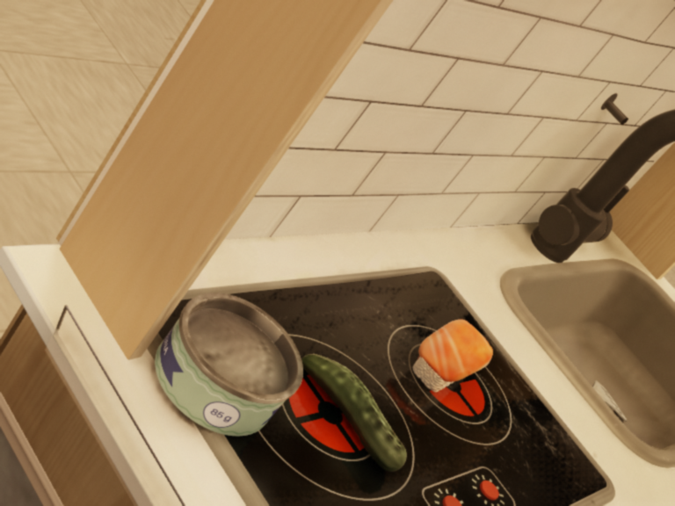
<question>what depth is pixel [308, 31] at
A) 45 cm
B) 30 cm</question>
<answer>A</answer>
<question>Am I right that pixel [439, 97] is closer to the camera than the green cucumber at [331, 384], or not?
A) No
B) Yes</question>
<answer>A</answer>
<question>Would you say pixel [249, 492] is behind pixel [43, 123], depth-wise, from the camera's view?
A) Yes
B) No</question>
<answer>B</answer>
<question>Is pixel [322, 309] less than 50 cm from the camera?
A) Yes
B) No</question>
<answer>B</answer>
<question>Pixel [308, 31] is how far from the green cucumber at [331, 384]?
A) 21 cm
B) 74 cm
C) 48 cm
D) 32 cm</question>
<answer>A</answer>
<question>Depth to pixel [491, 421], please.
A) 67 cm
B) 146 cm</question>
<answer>A</answer>
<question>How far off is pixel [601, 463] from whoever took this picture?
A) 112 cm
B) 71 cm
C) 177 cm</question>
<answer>B</answer>
